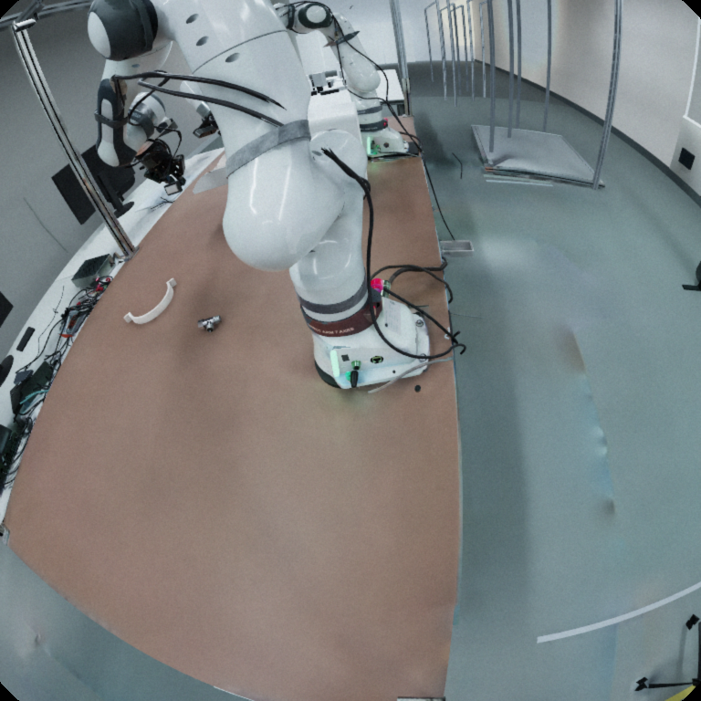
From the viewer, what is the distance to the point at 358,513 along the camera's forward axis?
47.6 centimetres

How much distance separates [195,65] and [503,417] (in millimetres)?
1427

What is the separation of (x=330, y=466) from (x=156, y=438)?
0.39 m

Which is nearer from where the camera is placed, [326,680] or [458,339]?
[326,680]

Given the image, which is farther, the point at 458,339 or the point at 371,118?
the point at 458,339

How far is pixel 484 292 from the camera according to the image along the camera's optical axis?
1.68 meters

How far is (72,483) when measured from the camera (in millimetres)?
565

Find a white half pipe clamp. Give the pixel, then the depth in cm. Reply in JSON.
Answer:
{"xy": [139, 320], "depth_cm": 83.8}

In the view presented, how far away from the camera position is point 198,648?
13.87 inches

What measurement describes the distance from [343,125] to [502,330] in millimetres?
1185

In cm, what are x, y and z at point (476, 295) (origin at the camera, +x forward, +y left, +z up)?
(168.1, -67.8, 29.6)

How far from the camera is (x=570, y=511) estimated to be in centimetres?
97.5

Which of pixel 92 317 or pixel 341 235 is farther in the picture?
pixel 92 317

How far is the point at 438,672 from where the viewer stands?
30.3 cm

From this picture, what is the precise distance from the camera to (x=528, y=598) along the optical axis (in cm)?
82.7

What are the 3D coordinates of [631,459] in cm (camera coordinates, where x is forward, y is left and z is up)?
(101.2, -120.2, -46.7)

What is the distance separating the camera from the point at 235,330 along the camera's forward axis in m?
0.76

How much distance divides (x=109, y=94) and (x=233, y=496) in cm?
71.9
